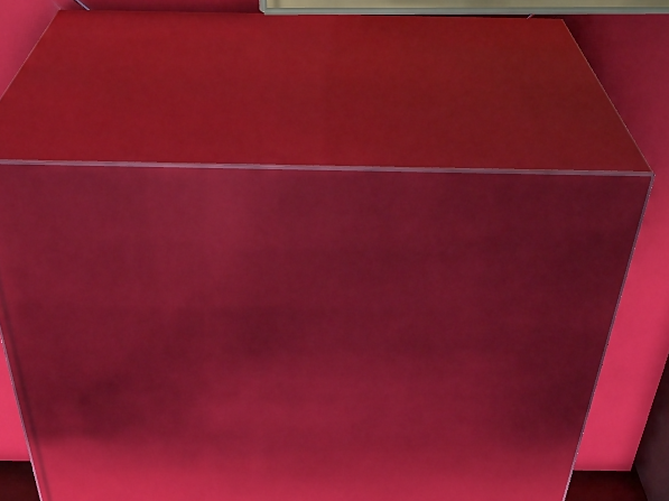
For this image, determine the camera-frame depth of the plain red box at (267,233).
10.8 cm
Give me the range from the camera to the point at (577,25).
14.6 cm
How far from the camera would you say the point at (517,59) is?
13.0 cm
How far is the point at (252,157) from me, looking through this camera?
10.5 cm
